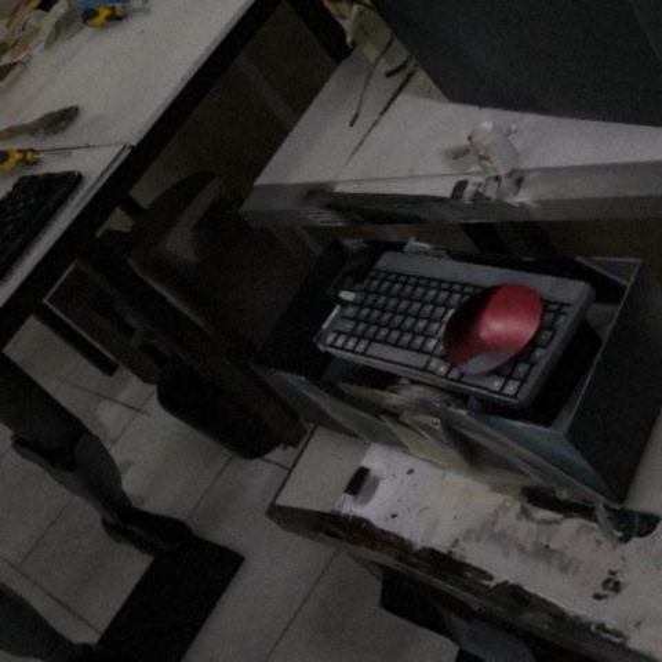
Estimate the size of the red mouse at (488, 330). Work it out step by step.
Actual size: about 10.0 cm
Opposite edges: (453, 366), (531, 288)
Size in pixels = sqrt((531 - 453)^2 + (366 - 288)^2) = 110 px
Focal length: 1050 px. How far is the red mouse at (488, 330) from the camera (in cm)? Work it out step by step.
Distance from the camera = focal length * actual size / size in pixels = 1050 * 10.0 / 110 = 95.5 cm
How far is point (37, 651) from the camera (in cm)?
154.7
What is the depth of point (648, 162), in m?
0.92
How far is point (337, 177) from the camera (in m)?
1.22
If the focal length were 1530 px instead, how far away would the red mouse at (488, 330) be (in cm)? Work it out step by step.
Distance from the camera = focal length * actual size / size in pixels = 1530 * 10.0 / 110 = 139.1 cm
